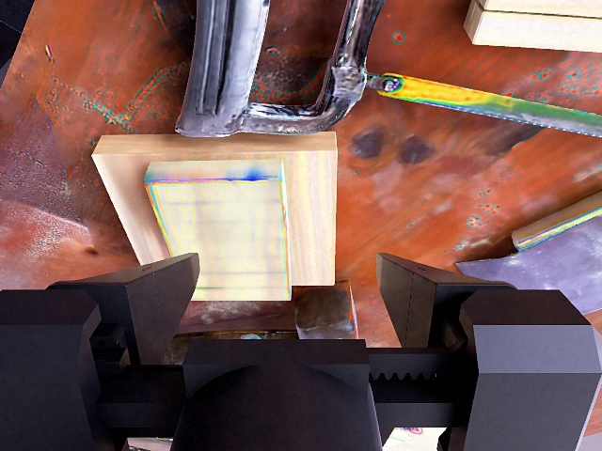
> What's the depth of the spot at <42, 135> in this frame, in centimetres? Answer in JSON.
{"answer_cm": 27.0}
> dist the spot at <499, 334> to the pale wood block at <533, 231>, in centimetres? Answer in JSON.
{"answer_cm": 21.4}
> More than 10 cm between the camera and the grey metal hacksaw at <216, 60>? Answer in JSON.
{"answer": true}
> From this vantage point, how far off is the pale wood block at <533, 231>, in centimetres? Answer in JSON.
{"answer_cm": 31.6}
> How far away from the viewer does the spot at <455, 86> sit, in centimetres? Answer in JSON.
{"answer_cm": 23.1}
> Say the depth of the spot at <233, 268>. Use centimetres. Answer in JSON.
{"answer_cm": 30.1}
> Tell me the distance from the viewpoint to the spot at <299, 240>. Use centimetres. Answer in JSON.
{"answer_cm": 30.5}
